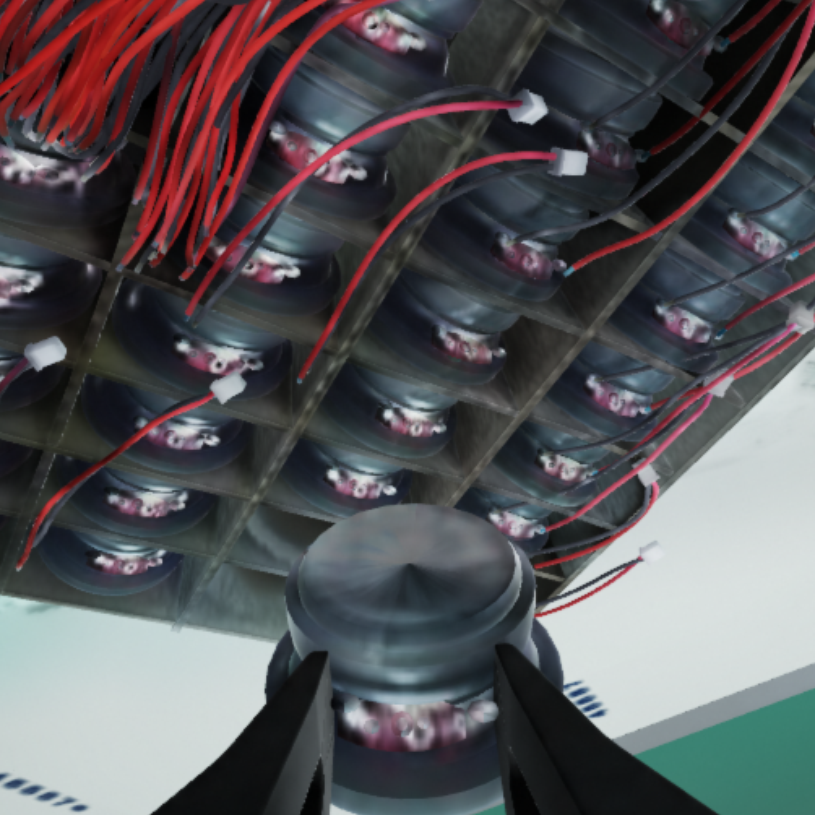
> The loudspeaker at 531,458: nearer than 70 mm to the end effector's fingertips? (yes/no)
No.
